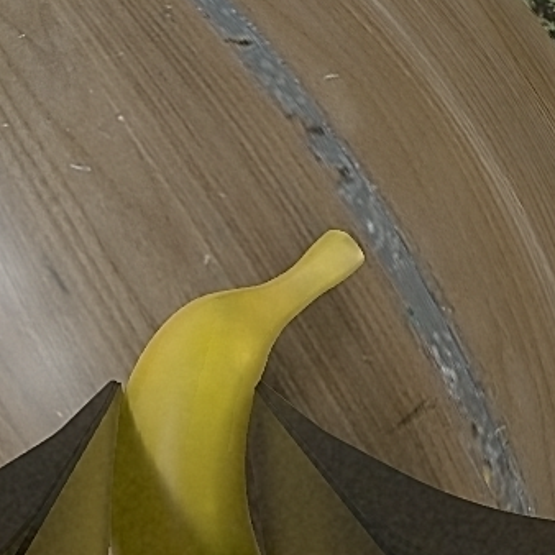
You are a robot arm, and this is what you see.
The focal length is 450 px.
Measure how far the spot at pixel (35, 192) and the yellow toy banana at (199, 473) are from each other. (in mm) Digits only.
139
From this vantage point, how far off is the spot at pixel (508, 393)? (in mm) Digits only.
221
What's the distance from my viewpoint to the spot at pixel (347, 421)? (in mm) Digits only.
191
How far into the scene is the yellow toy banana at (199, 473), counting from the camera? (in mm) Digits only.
86
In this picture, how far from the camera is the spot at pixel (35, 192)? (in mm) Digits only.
166
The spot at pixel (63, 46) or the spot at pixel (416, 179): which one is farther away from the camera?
spot at pixel (416, 179)
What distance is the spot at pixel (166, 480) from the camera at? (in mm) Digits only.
84
